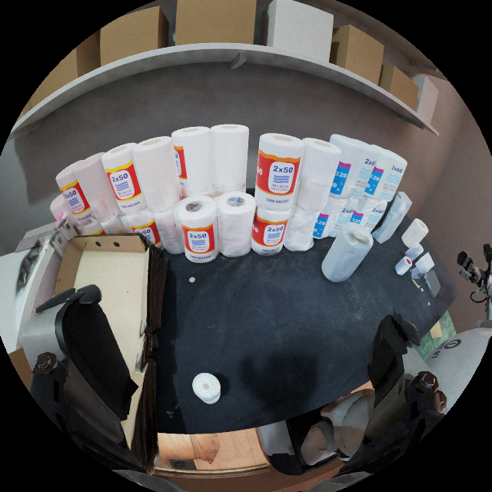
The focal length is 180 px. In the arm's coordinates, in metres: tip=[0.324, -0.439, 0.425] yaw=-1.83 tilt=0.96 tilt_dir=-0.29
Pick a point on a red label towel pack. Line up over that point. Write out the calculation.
Red label towel pack: at (290, 171)
Where the gripper would land: (237, 366)
Error right in the image ≈ 0.105 m
Error up in the image ≈ 0.359 m
Image right, in the arm's axes = (cos(yaw), sin(yaw)) = (cos(-1.83), sin(-1.83)) = (-0.256, -0.967)
Image up, in the arm's axes = (-sin(yaw), cos(yaw)) = (0.967, -0.256)
Move = error right · image right + error up · image up = 0.105 · (-0.256, -0.967) + 0.359 · (0.967, -0.256) = (0.320, -0.193) m
New position = tip + move = (0.324, -0.439) + (0.320, -0.193) = (0.644, -0.632) m
Distance to move = √(0.320² + (-0.193)²) = 0.374 m
Already lined up (within 0.02 m)? 0.374 ≥ 0.02, so no
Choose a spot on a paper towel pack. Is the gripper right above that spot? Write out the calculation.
Paper towel pack: at (277, 224)
Where the gripper would land: (237, 366)
Error right in the image ≈ 0.099 m
Error up in the image ≈ 0.346 m
Image right, in the arm's axes = (cos(yaw), sin(yaw)) = (cos(-1.83), sin(-1.83)) = (-0.256, -0.967)
Image up, in the arm's axes = (-sin(yaw), cos(yaw)) = (0.967, -0.256)
Move = error right · image right + error up · image up = 0.099 · (-0.256, -0.967) + 0.346 · (0.967, -0.256) = (0.309, -0.184) m
New position = tip + move = (0.324, -0.439) + (0.309, -0.184) = (0.633, -0.623) m
Distance to move = √(0.309² + (-0.184)²) = 0.360 m
Lined up (within 0.02 m)? 0.360 ≥ 0.02, so no
